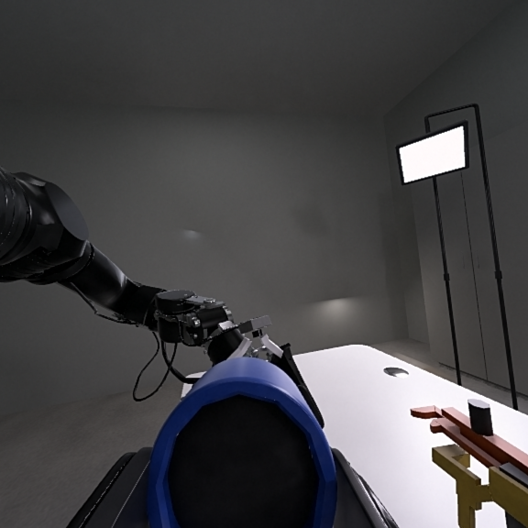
How far from the tips of my gripper is the fixture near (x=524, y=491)?
A. 15 centimetres B. 24 centimetres
Answer: B. 24 centimetres
